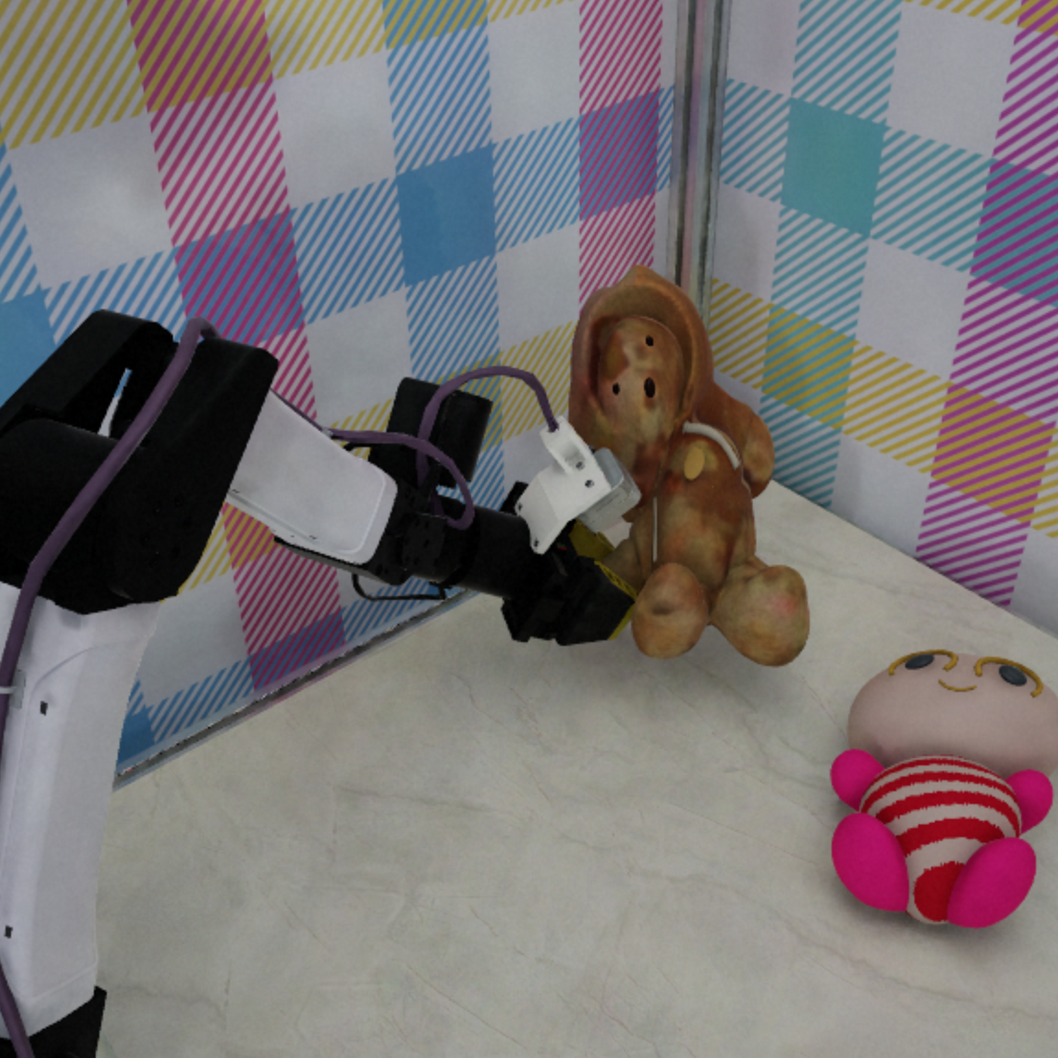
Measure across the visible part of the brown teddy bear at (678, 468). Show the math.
Real size ≈ 25.2 cm
Endpoints: (633, 266), (715, 627)
Size in pixels = √((715 - 633)² + (627 - 266)²) = 370 px
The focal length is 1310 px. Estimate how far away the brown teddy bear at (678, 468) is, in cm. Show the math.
Depth = focal length × real size / size in pixels = 1310 × 25.2 / 370 = 89.2 cm
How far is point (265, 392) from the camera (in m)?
0.59
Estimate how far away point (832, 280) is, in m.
1.04
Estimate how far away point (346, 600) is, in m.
1.07
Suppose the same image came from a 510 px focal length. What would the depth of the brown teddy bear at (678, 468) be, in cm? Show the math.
Depth = focal length × real size / size in pixels = 510 × 25.2 / 370 = 34.7 cm
